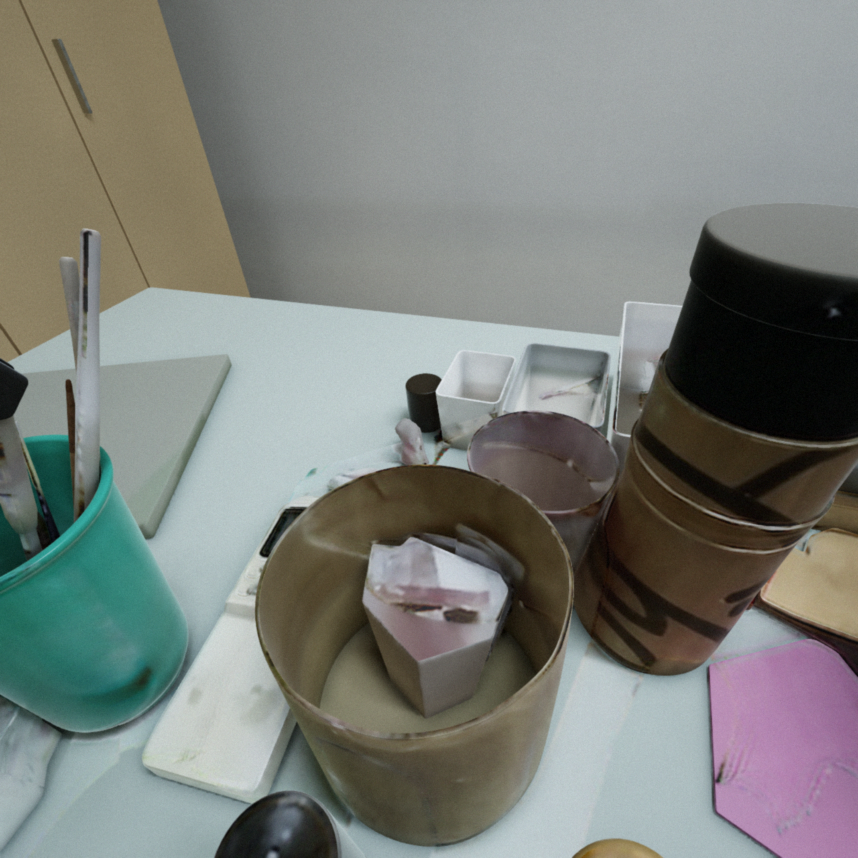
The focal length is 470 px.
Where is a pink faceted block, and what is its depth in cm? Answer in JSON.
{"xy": [465, 606], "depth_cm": 21.2}
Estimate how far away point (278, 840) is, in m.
0.114
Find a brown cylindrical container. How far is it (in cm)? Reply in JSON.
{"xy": [454, 779], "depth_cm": 14.7}
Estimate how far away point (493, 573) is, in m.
0.225
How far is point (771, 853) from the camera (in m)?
0.182
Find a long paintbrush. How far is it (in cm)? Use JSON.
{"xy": [90, 329], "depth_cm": 16.0}
